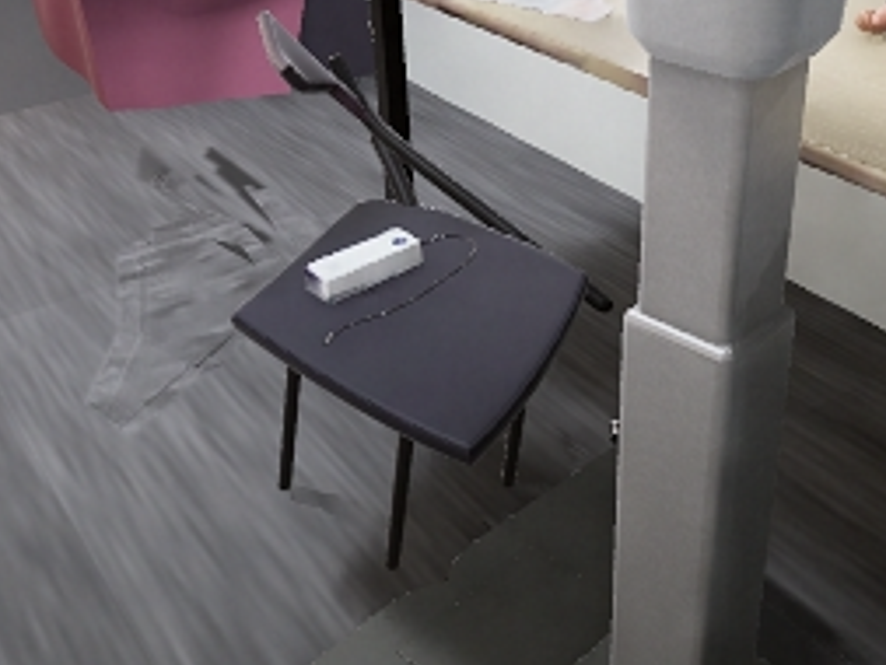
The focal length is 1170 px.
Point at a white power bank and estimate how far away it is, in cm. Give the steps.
Location: (362, 257)
Opposite edges: (308, 288), (418, 241)
Size in the image = sqrt((418 - 308)^2 + (288 - 241)^2) = 120 px
Real size: about 16.0 cm
Depth = focal length * real size / size in the image = 1170 * 16.0 / 120 = 156.0 cm
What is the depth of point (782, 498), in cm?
176.5
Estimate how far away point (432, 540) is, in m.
1.718
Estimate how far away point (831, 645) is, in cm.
151.6
